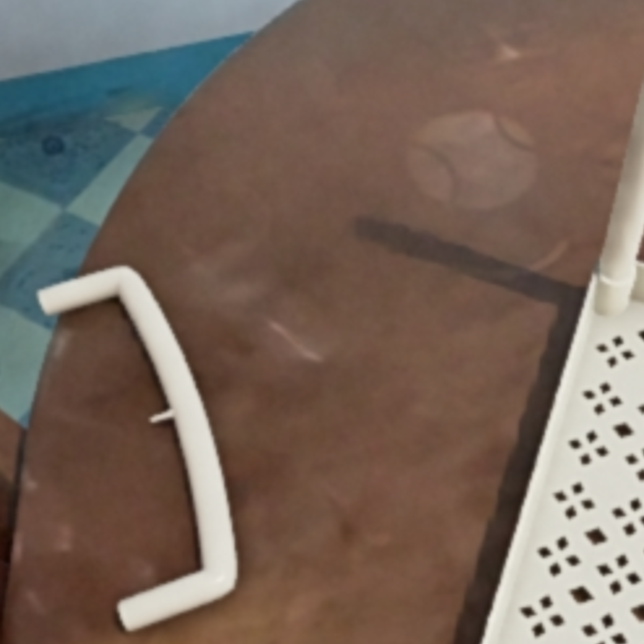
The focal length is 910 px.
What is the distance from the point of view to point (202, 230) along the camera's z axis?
0.52 meters

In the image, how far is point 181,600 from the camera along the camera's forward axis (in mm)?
376

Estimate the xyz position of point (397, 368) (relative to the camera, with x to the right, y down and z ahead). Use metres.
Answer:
(0.038, 0.024, 0.448)

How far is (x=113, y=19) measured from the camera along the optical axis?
169.2 cm

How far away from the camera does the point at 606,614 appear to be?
1.164 ft

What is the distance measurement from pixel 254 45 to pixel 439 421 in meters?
0.29

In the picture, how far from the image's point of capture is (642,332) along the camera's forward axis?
44.5 centimetres

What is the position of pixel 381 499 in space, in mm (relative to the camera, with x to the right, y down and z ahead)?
(27, 81, 407)

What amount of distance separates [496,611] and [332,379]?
152 mm

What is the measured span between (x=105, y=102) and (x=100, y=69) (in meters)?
0.07

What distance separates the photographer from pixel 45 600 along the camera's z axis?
39.6 cm

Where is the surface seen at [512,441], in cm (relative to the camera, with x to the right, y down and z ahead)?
(8.9, 5.6, 41.7)

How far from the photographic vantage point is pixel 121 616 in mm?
374

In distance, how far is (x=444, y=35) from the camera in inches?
23.32

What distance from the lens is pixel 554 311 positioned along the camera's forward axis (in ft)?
1.50
